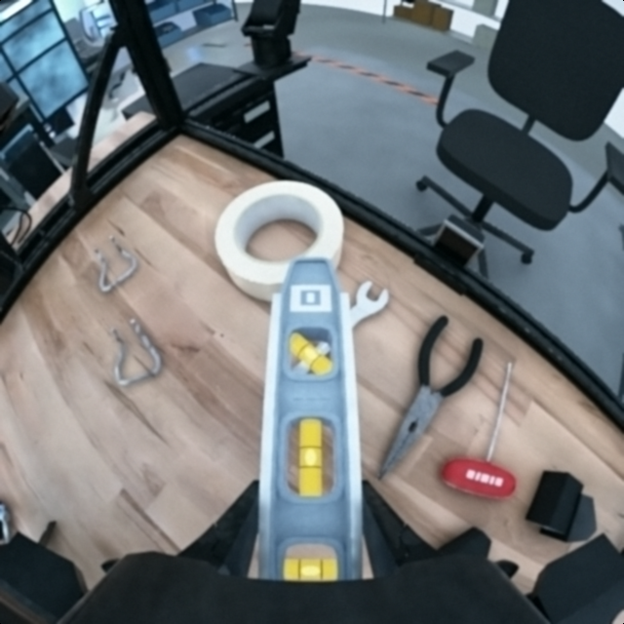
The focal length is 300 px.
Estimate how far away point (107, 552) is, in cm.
18.5
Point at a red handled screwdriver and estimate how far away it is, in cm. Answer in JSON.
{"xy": [494, 478], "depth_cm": 19.7}
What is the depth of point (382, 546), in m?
0.08
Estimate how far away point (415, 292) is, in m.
0.28
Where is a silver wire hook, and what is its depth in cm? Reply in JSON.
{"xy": [126, 381], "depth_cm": 24.8}
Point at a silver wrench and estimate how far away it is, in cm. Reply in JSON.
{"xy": [356, 313], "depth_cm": 26.5}
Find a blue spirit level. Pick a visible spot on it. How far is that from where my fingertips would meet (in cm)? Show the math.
Where the fingertips would meet: pixel (310, 488), depth ~ 12.1 cm
Blue spirit level: pixel (309, 310), depth ~ 16.4 cm
Ahead = object depth - fingertip depth = 16.4 - 12.1 = 4.3 cm
Right of the fingertips ~ -0.1 cm
Down from the fingertips ~ -8.1 cm
Straight-line distance = sqrt(ahead**2 + right**2 + down**2) = sqrt(4.3**2 + (-0.1)**2 + (-8.1)**2) = 9.2 cm
